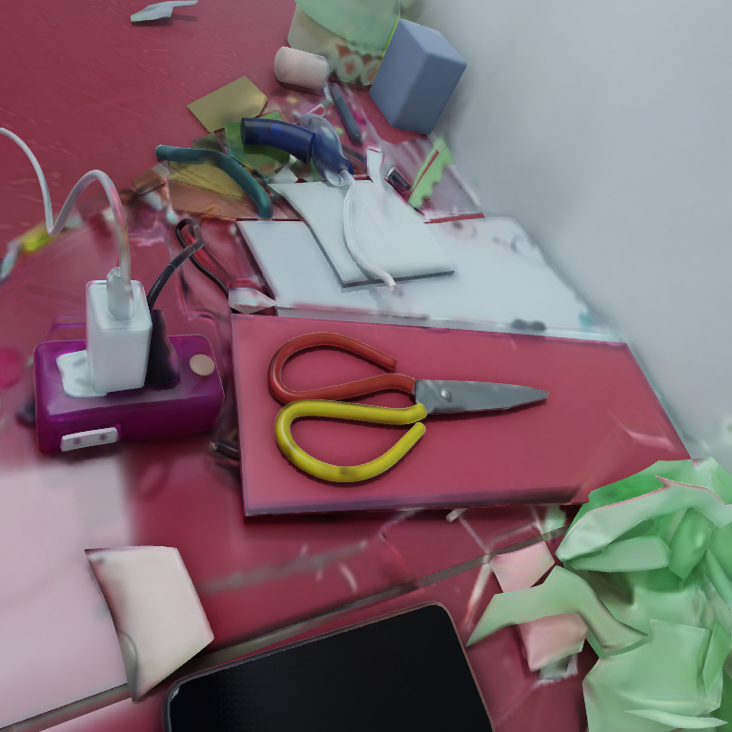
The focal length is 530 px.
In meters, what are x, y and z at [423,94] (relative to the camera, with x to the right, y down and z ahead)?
(0.078, -0.367, 0.718)

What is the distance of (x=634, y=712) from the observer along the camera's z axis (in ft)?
0.93

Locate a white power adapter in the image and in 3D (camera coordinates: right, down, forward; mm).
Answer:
(117, 340), at (-125, -13, 267)

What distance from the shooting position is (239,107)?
0.60 m

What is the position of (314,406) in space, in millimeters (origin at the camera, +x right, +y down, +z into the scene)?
(-35, 27, 354)

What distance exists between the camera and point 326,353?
15.62 inches

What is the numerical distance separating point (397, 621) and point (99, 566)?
0.531ft

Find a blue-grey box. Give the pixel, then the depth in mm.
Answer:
(414,99), 718 mm

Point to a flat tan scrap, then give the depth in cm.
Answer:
(213,117), 56.5 cm

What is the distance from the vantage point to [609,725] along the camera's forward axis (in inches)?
11.99

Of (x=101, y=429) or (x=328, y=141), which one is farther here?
(x=328, y=141)

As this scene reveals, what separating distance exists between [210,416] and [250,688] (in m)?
0.15

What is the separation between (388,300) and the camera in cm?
46.7

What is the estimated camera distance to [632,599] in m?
0.36

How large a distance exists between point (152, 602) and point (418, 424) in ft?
0.65

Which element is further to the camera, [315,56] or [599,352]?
[315,56]

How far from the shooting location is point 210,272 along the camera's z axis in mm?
420

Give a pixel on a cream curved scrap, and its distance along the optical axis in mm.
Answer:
[155, 620], 255 mm

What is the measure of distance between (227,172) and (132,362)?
0.25 m

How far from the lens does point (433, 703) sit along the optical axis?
0.930 ft

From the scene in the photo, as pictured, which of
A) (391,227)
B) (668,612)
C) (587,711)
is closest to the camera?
(587,711)
